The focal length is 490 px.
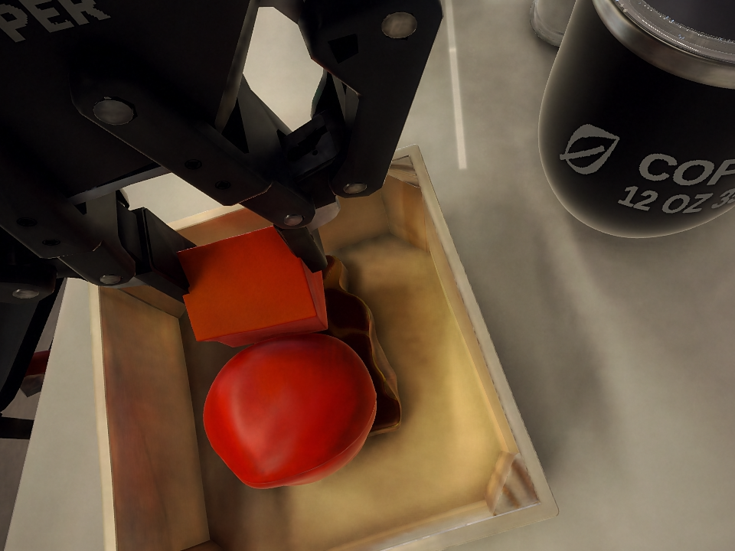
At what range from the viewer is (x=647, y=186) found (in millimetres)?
160

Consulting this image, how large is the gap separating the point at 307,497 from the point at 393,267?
0.105 metres

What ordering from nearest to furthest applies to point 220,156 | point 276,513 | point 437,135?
point 220,156
point 276,513
point 437,135

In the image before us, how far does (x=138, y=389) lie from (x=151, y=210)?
4.69 inches

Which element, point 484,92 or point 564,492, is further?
point 484,92

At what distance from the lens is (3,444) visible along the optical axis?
118.5 cm

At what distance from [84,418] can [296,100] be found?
7.70 inches

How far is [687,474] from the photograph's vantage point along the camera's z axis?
18.3 cm

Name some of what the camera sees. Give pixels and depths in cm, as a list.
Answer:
- black tumbler (614, 93): 14.1 cm
- red toy tomato (280, 386): 16.1 cm
- red block (240, 285): 16.0 cm

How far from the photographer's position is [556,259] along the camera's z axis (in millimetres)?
223

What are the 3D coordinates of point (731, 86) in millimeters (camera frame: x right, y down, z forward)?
(92, -48, 119)

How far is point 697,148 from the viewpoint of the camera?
139 mm

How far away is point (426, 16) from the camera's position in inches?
3.19

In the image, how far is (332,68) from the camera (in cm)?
8.7

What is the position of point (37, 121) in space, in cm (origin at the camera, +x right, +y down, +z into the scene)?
(-5.5, -2.6, 8.5)

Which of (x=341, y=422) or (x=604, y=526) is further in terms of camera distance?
(x=604, y=526)

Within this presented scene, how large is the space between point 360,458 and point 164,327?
10.4cm

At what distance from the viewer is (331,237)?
22.7 centimetres
